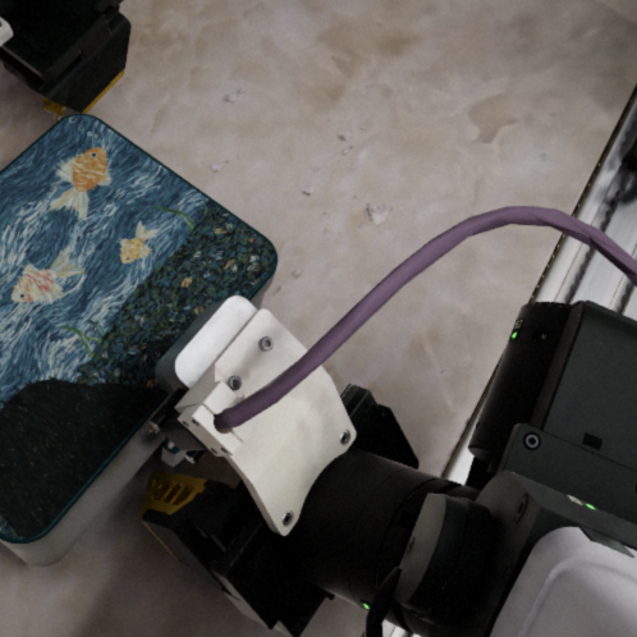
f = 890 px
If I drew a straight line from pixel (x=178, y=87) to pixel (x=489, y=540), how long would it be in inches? Approximately 15.1 inches.
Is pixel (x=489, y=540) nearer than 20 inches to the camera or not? Yes.
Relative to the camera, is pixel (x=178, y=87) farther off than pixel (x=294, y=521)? Yes.
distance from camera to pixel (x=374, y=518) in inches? Approximately 12.8 inches.
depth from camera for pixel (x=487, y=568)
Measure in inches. Approximately 9.0 inches.
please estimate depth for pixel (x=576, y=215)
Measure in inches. Approximately 21.7 inches.
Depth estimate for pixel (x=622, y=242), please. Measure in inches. Approximately 21.5 inches.
